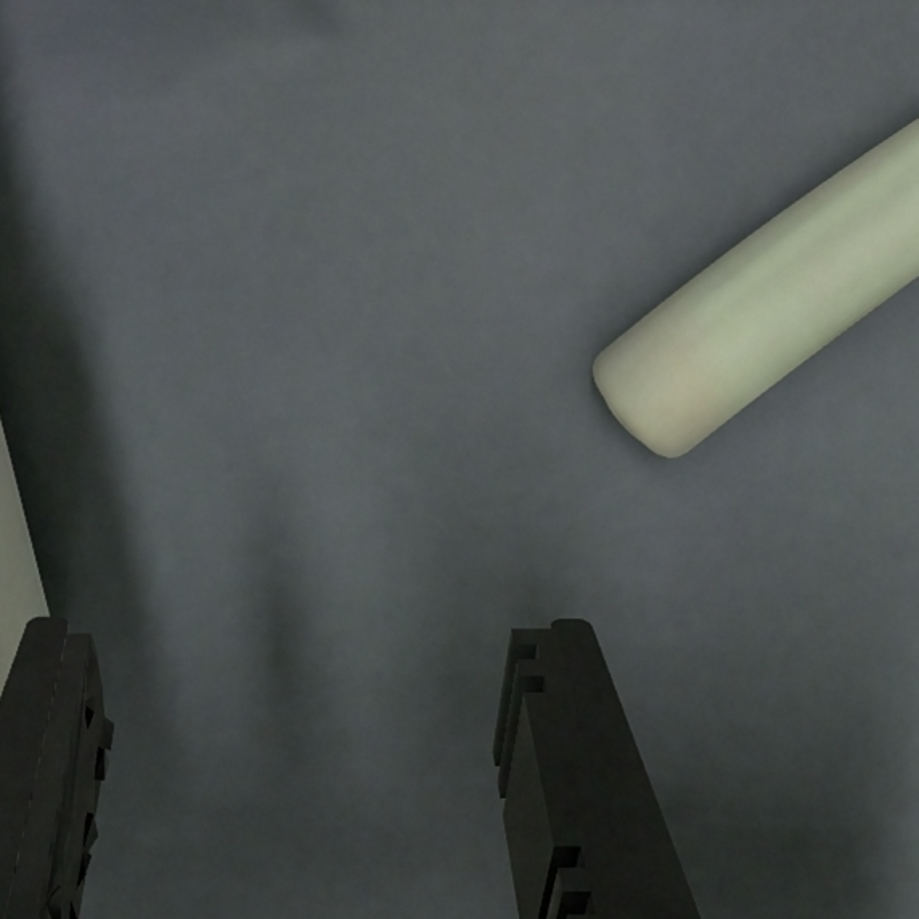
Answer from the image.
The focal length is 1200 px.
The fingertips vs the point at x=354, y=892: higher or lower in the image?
higher
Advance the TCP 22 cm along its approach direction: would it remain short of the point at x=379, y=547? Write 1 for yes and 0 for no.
0
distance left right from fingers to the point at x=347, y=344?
0.7 cm to the right
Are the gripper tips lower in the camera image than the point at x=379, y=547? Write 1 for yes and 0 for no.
1
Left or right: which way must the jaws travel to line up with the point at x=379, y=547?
right
